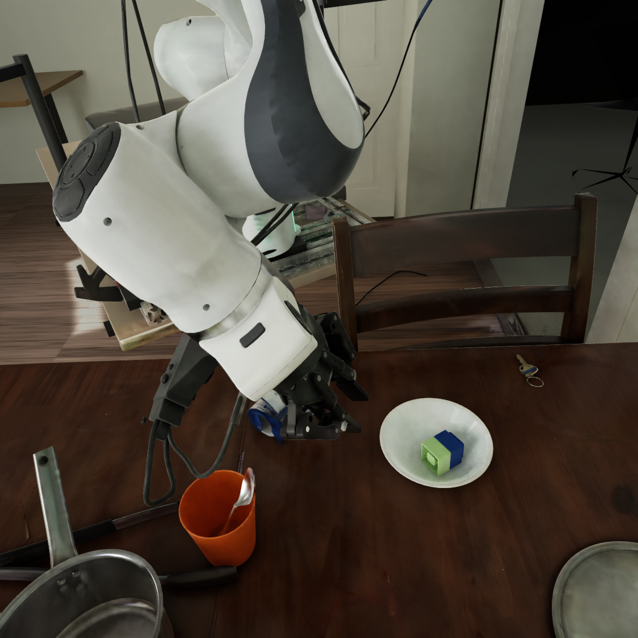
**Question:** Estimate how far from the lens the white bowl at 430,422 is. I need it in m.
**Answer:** 0.663 m

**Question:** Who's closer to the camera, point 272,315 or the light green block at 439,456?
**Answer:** Point 272,315

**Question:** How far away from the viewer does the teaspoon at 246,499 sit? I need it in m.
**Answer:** 0.513 m

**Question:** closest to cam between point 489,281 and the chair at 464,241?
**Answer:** The chair at 464,241

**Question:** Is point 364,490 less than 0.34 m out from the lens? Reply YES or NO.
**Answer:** NO

